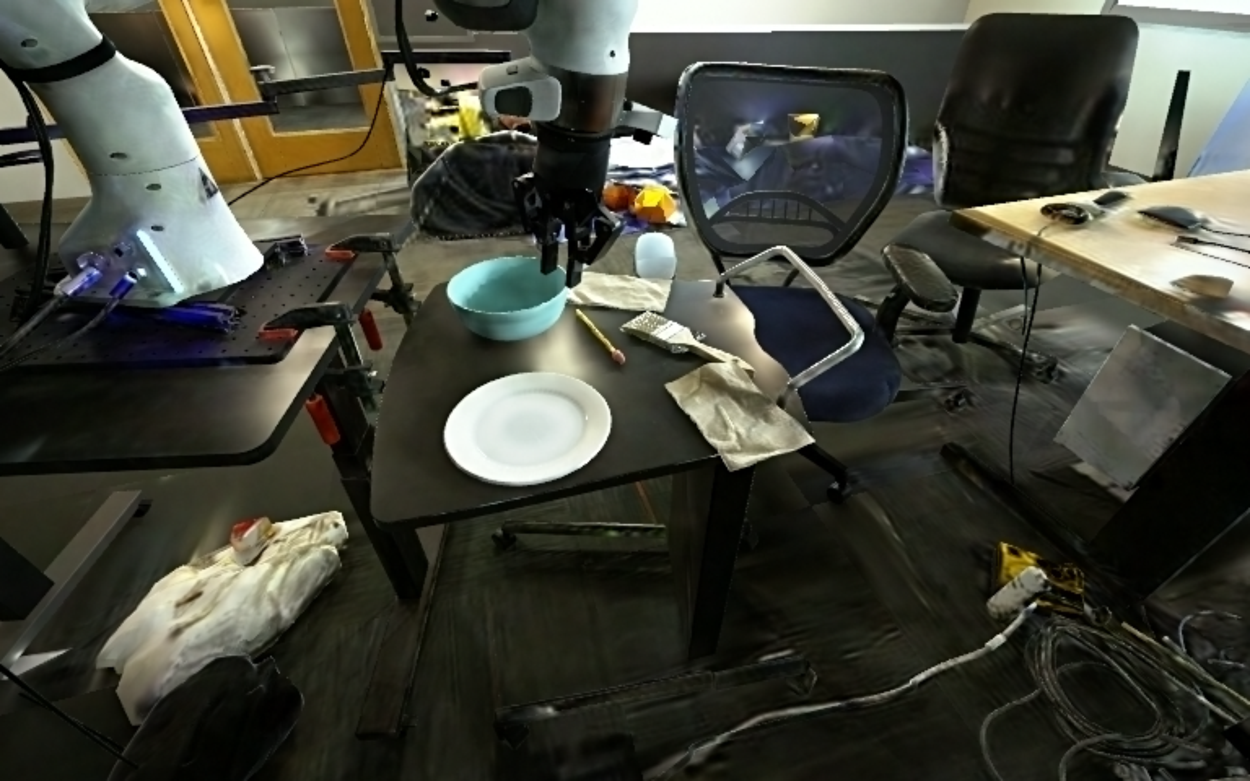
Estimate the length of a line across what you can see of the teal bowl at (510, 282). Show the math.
Actual size ~ 17.1 cm
Opposite edges: (449, 298), (565, 298)
Size in the image = 565 - 449 = 116 px
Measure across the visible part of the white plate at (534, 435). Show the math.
Actual size ~ 18.8 cm
Opposite edges: (444, 428), (610, 428)
Size in the image = 610 - 444 = 166 px
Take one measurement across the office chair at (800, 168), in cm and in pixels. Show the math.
Actual size ~ 52.4 cm
Opposite edges: (675, 168), (903, 168)
Size in the image = 903 - 675 = 228 px
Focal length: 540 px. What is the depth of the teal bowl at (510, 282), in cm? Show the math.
Distance from the camera = focal length * actual size / size in the image = 540 * 17.1 / 116 = 79.6 cm
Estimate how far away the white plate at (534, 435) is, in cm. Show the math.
Distance from the camera = focal length * actual size / size in the image = 540 * 18.8 / 166 = 61.2 cm
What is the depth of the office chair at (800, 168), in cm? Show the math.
Distance from the camera = focal length * actual size / size in the image = 540 * 52.4 / 228 = 124.1 cm
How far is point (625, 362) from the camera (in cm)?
74.0
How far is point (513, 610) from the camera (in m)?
1.204
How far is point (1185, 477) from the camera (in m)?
1.067
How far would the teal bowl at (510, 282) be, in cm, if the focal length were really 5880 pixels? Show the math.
Distance from the camera = focal length * actual size / size in the image = 5880 * 17.1 / 116 = 866.8 cm
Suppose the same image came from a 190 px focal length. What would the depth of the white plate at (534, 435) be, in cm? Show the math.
Distance from the camera = focal length * actual size / size in the image = 190 * 18.8 / 166 = 21.5 cm
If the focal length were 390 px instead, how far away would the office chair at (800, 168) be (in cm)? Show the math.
Distance from the camera = focal length * actual size / size in the image = 390 * 52.4 / 228 = 89.6 cm
